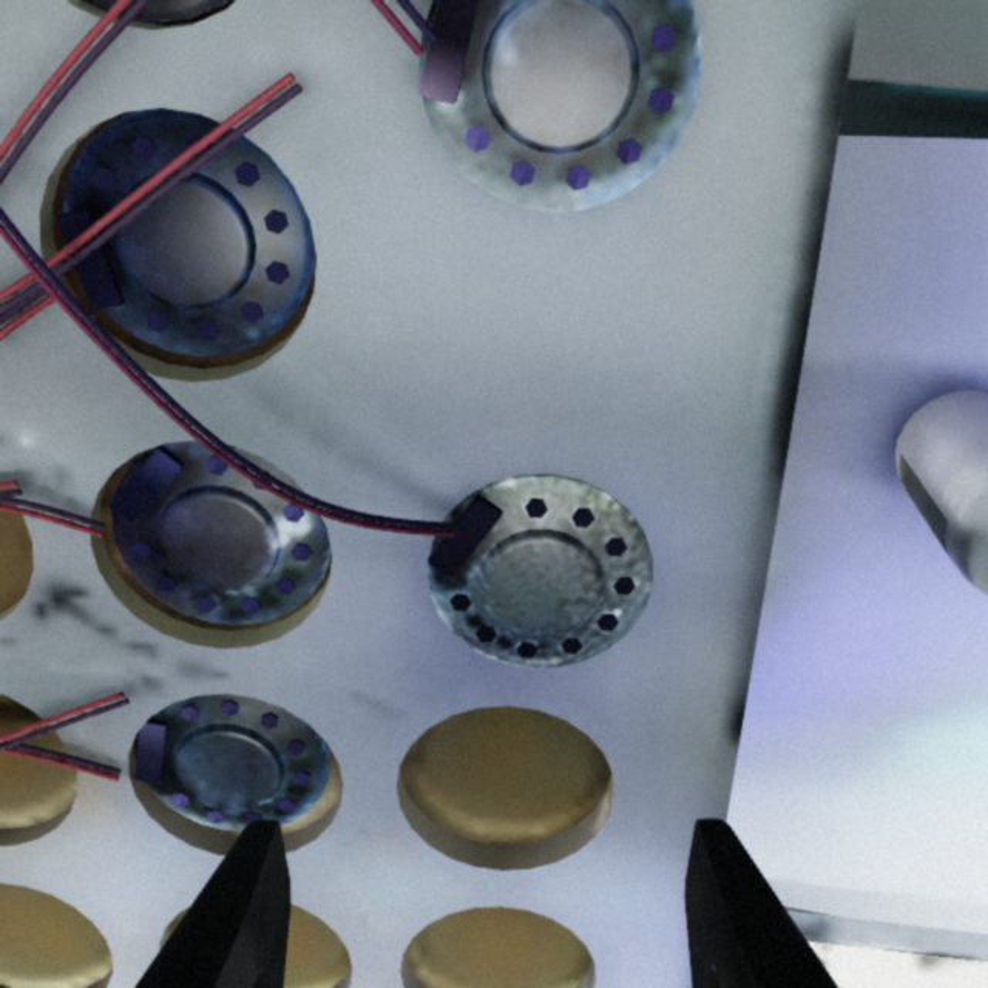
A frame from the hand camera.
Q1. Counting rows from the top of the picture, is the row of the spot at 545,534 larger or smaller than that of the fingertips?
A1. smaller

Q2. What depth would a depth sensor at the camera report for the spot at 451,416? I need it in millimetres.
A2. 139 mm

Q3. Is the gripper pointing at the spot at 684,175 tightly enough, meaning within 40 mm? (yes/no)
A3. no

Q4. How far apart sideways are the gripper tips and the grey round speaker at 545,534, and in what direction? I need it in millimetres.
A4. right 7 mm

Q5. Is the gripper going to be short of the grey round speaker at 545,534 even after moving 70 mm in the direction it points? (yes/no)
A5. no

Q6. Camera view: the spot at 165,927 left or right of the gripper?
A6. left

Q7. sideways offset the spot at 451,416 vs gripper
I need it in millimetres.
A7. left 5 mm

